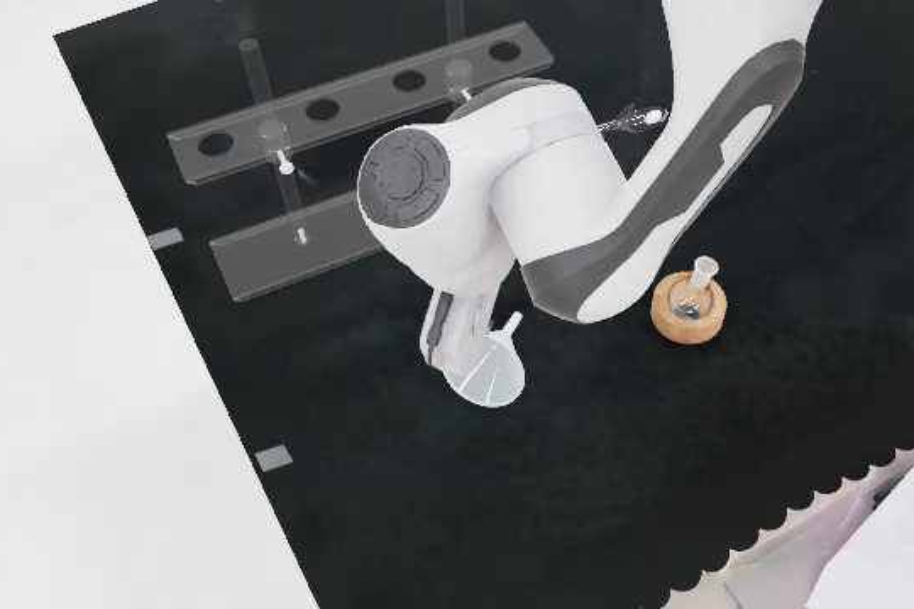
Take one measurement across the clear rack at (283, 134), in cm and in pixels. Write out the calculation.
Actual size ≈ 34.8 cm
Edges: (245, 170), (553, 55)
Apparent size = √((553 − 245)² + (170 − 55)²) = 329 px
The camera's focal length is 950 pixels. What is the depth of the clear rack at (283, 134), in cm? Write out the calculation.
Depth = focal length × actual size ÷ apparent size = 950 × 34.8 ÷ 329 = 100.5 cm
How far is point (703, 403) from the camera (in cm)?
99.3
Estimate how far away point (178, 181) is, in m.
1.178
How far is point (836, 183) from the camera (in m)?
1.185
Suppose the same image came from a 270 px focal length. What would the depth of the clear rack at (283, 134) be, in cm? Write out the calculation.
Depth = focal length × actual size ÷ apparent size = 270 × 34.8 ÷ 329 = 28.6 cm
